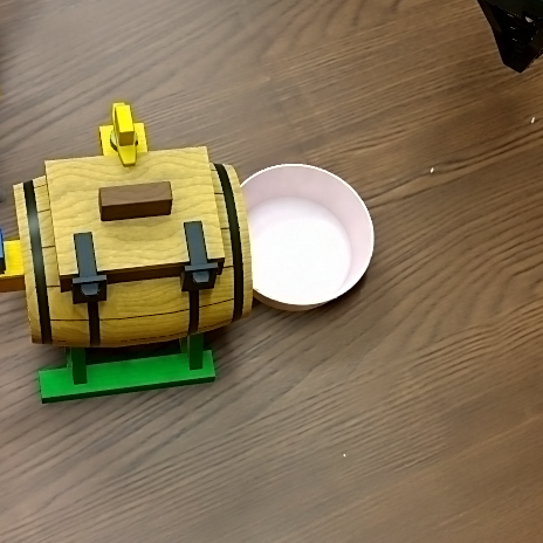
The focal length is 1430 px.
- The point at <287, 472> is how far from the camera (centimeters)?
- 108.8 cm
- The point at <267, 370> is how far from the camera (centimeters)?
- 111.7 cm
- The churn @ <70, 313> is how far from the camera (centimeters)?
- 95.9 cm
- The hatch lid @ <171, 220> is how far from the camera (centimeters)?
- 94.6 cm
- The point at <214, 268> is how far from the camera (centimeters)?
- 92.9 cm
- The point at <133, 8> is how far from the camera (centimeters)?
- 122.6 cm
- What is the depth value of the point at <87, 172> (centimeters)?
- 95.2 cm
